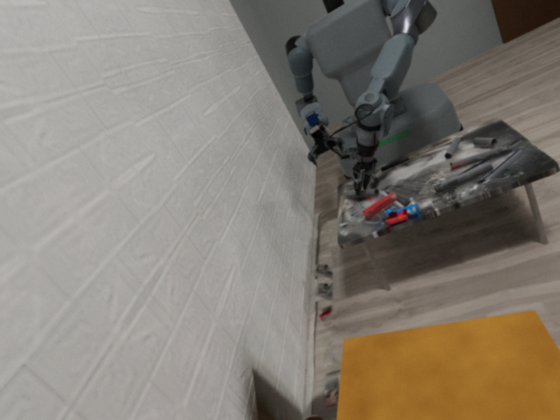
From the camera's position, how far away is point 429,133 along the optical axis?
1575 millimetres

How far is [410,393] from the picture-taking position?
1.895 ft

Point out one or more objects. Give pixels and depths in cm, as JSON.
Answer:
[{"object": "blue pipe fitting", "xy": [391, 220], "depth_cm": 98.8}, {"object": "red angular handle", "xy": [386, 199], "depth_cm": 109.7}]

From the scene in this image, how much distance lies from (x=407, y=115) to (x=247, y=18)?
1.472m

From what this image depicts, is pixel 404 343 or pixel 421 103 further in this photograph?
pixel 421 103

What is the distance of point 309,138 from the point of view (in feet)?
9.106

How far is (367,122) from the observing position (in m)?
1.020

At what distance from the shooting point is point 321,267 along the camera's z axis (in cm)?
141.3

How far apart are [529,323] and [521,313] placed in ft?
0.071

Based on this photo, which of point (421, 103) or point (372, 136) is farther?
point (421, 103)

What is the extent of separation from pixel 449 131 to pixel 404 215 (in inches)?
32.08

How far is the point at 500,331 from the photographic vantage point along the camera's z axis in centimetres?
58.7

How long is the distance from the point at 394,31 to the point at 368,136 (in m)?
0.340

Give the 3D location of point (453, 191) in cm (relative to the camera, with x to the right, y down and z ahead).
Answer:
(46.2, -4.9, 96.2)

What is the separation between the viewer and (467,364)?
1.867 ft

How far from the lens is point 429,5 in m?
1.076

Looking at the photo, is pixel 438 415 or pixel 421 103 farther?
pixel 421 103

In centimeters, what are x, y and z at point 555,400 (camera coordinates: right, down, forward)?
(35.9, 24.8, 47.1)
